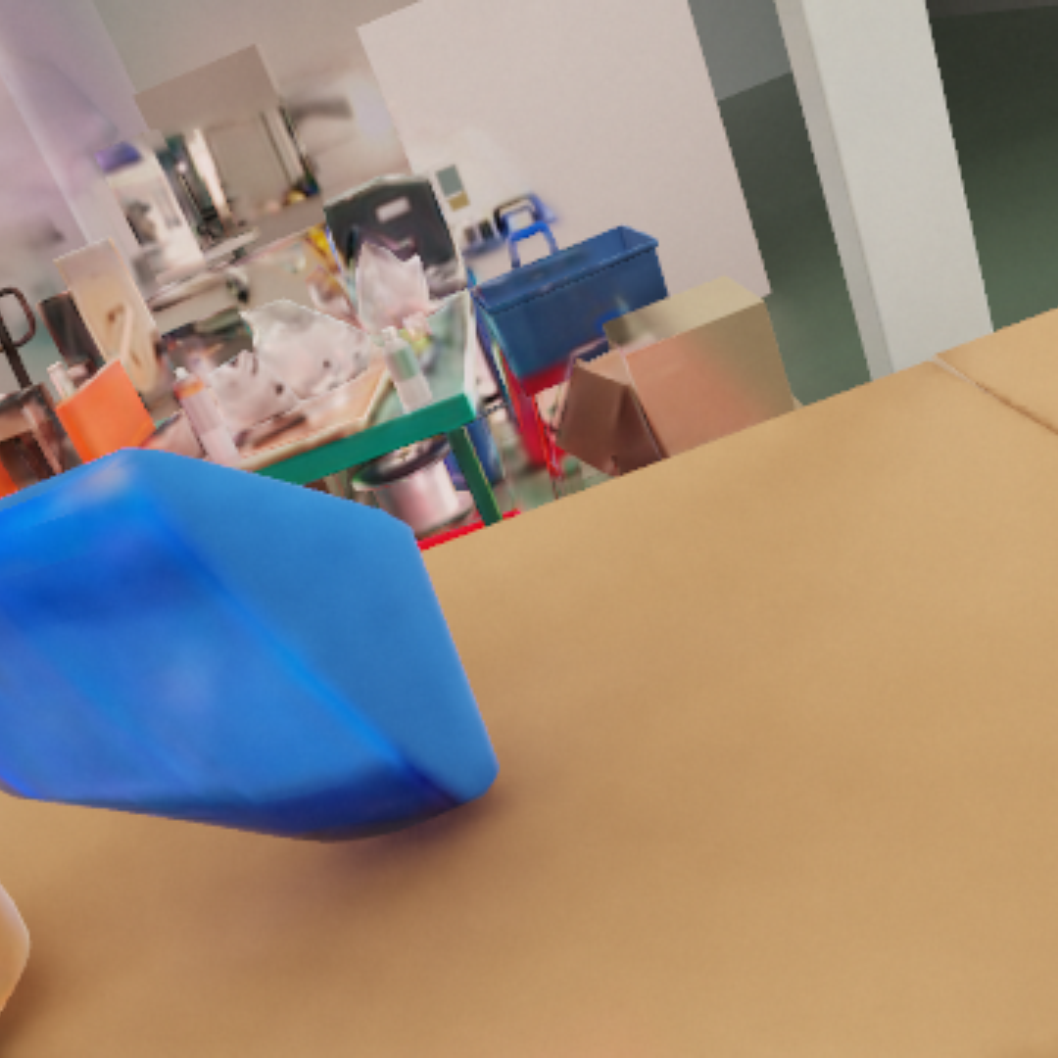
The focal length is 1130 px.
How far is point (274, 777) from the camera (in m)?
0.264
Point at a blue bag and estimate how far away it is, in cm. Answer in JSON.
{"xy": [351, 662], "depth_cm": 25.8}
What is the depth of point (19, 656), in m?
0.250
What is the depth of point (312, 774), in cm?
26.5
